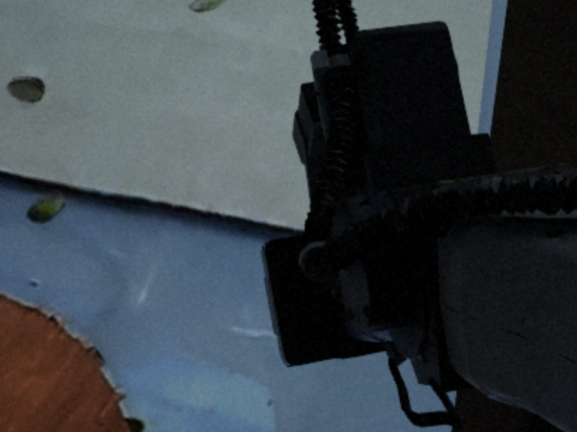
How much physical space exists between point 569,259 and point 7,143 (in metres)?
0.634

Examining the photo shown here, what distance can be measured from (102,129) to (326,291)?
1.341 ft

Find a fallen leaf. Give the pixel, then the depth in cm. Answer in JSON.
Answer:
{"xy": [44, 210], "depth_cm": 70.1}

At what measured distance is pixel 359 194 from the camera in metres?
0.363

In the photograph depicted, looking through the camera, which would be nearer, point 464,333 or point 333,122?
point 464,333

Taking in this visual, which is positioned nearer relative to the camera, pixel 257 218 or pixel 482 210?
pixel 482 210

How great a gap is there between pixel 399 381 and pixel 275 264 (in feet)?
0.288

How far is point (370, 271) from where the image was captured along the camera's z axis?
10.52 inches

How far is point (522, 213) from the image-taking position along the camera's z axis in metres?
0.218

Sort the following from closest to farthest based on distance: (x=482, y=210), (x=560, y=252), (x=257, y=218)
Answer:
(x=560, y=252) < (x=482, y=210) < (x=257, y=218)

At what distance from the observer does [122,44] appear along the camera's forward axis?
849mm

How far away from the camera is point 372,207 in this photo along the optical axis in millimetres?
296

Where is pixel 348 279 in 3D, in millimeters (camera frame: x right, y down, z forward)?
(20, 22, 289)

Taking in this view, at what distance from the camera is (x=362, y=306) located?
27.7 cm

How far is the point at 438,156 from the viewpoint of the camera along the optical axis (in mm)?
326

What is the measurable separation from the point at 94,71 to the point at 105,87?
1.11 inches

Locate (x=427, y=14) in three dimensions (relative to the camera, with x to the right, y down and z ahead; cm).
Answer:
(14.8, -21.4, 90.1)

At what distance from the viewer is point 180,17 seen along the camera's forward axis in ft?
2.906
